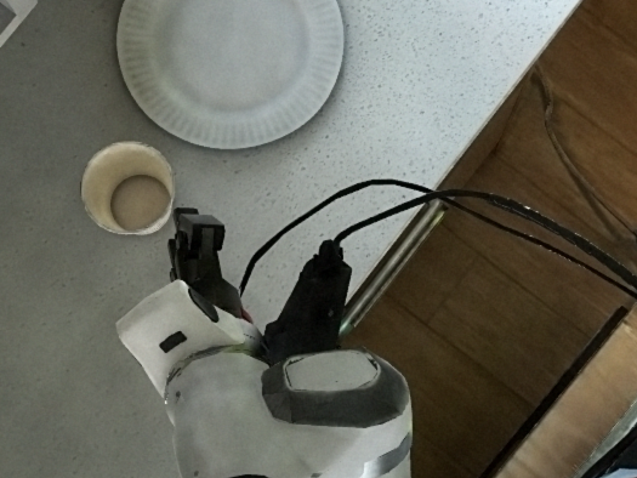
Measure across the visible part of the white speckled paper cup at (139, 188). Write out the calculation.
Physical size ~ 8.9 cm
Edge pixels: (80, 188), (174, 188)
Apparent size = 174 - 80 = 94 px
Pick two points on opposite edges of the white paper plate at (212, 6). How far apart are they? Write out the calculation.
Physical size ~ 22.8 cm
Edge pixels: (116, 39), (343, 39)
Apparent size = 343 - 116 = 227 px
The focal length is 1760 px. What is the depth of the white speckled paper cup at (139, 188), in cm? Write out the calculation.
Distance from the camera = focal length * physical size / apparent size = 1760 * 8.9 / 94 = 166.6 cm
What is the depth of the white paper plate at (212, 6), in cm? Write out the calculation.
Distance from the camera = focal length * physical size / apparent size = 1760 * 22.8 / 227 = 176.8 cm
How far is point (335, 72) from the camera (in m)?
1.786
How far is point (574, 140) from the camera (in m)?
2.739
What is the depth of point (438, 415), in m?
2.674
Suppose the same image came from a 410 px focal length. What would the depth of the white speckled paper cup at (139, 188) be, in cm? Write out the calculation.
Distance from the camera = focal length * physical size / apparent size = 410 * 8.9 / 94 = 38.8 cm
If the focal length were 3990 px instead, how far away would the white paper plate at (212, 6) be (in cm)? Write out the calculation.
Distance from the camera = focal length * physical size / apparent size = 3990 * 22.8 / 227 = 400.8 cm
